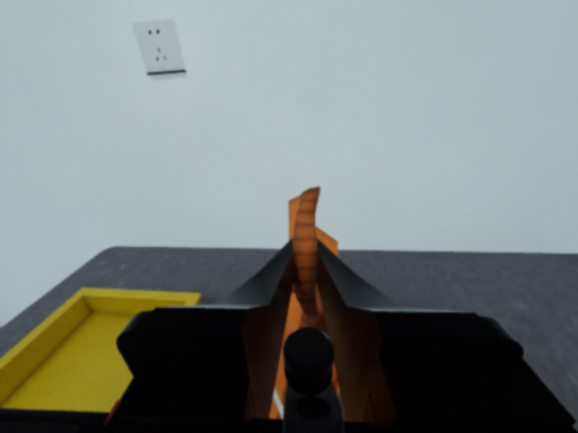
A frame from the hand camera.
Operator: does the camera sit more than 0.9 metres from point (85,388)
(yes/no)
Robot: no
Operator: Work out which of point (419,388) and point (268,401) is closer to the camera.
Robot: point (419,388)
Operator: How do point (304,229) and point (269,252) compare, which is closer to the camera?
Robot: point (304,229)
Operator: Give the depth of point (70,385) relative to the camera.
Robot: 0.400 metres
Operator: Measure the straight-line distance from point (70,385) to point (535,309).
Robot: 0.879 metres
